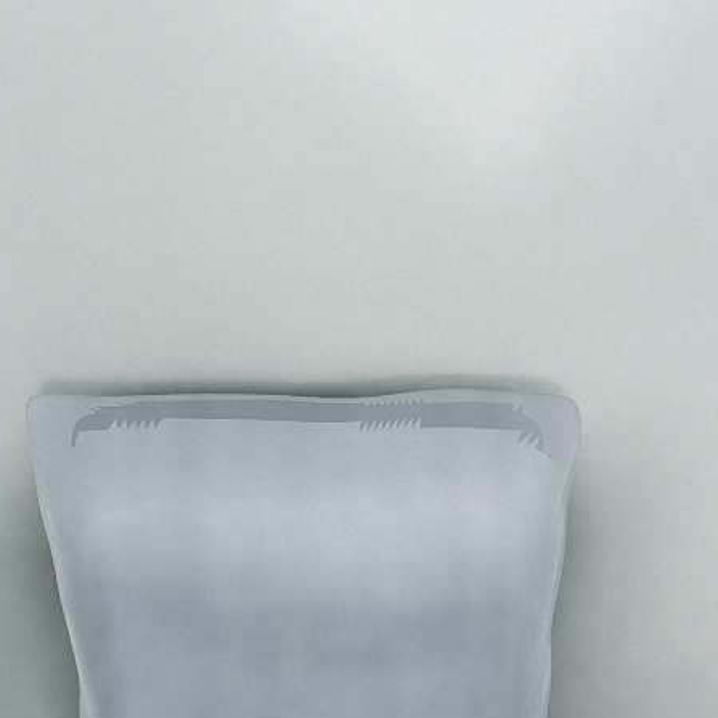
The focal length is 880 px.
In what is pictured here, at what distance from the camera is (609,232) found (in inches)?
5.14

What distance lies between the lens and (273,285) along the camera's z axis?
134mm

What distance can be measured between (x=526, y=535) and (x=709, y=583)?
49 mm

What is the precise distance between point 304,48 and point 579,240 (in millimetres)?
49

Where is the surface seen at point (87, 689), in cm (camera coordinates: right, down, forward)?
(-4.4, 5.4, 14.3)

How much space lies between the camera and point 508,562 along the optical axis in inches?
5.03

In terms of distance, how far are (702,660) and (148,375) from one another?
0.371 feet

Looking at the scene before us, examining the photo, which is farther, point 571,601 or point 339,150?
point 571,601

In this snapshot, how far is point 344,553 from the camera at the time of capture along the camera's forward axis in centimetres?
12.6

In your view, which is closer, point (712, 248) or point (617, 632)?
point (712, 248)

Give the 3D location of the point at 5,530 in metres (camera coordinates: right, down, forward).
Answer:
(-0.061, 0.030, 0.152)

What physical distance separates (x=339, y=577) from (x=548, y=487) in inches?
1.31

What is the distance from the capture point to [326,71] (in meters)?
0.122

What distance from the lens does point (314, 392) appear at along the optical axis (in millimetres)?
141

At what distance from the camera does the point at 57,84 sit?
12.3 cm

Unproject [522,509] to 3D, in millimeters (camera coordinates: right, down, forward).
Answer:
(24, 22, 127)

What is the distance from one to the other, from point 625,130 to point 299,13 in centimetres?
4.9

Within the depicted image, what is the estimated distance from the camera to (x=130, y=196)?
0.424 feet

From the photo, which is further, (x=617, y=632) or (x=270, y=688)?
(x=617, y=632)

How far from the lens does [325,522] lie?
0.125 meters
